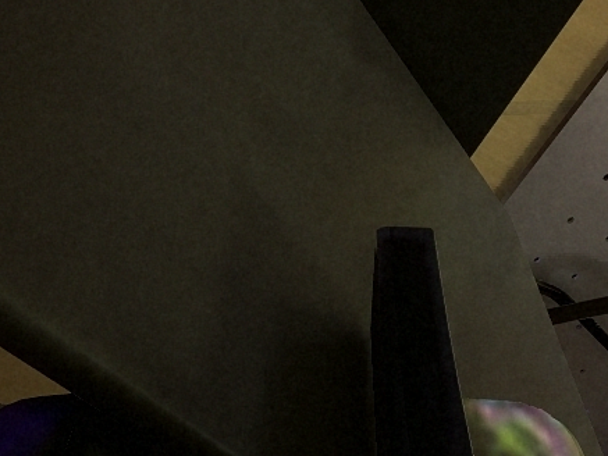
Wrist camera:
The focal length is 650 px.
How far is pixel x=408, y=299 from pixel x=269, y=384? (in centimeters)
1.9cm.
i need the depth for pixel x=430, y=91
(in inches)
12.1in.
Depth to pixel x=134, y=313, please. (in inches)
2.4in.
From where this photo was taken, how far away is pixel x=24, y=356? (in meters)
0.053m.
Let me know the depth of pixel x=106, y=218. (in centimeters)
6.4cm.
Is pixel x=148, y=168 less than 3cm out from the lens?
No.
